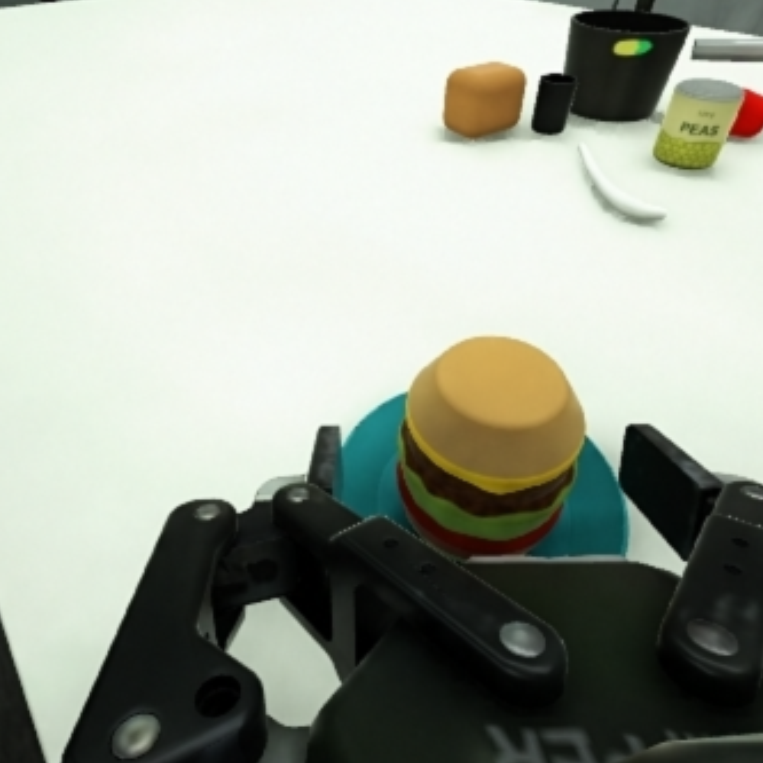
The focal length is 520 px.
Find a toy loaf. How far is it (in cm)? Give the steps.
Location: (489, 108)
Endpoints: (445, 100), (522, 100)
Apparent span = 522 − 445 = 77 px
Real span ≈ 6.2 cm
Depth = focal length × real span / apparent span = 520 × 6.2 / 77 = 41.9 cm
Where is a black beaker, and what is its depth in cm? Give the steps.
Location: (553, 95)
Endpoints: (547, 134), (560, 73)
Apparent span = √((560 − 547)² + (134 − 73)²) = 62 px
Real span ≈ 5.0 cm
Depth = focal length × real span / apparent span = 520 × 5.0 / 62 = 41.9 cm
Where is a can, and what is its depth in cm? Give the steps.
Location: (702, 101)
Endpoints: (667, 112), (728, 135)
Apparent span = √((728 − 667)² + (135 − 112)²) = 65 px
Real span ≈ 4.4 cm
Depth = focal length × real span / apparent span = 520 × 4.4 / 65 = 35.2 cm
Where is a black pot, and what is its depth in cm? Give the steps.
Location: (622, 53)
Endpoints: (566, 57), (671, 72)
Apparent span = √((671 − 566)² + (72 − 57)²) = 106 px
Real span ≈ 8.5 cm
Depth = focal length × real span / apparent span = 520 × 8.5 / 106 = 41.7 cm
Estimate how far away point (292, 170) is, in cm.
38.9
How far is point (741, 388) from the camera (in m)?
0.22
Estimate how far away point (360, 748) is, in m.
0.06
